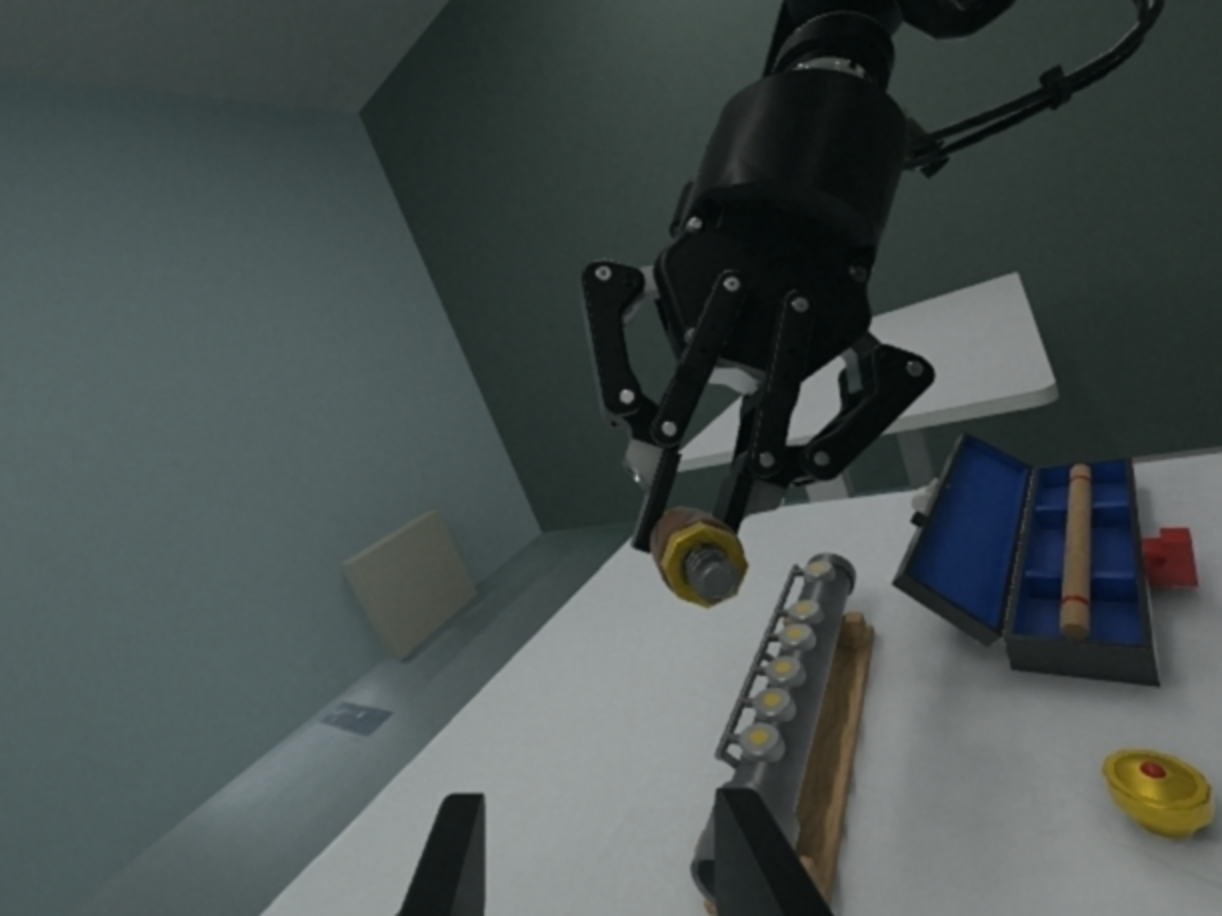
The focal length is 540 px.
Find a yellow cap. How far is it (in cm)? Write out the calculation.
Pixel: (1153, 777)
Opposite edges: (1139, 823), (1176, 758)
Size in pixels = sqrt((1176 - 1139)^2 + (823 - 758)^2) = 75 px
Actual size ≈ 3.2 cm
Depth = focal length * actual size / size in pixels = 540 * 3.2 / 75 = 23.0 cm
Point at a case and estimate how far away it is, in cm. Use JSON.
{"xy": [975, 533], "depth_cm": 41.4}
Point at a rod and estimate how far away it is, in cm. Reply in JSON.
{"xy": [1073, 569], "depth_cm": 35.1}
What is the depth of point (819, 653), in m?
0.343
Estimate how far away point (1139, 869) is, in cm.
22.1
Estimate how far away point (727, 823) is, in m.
0.079
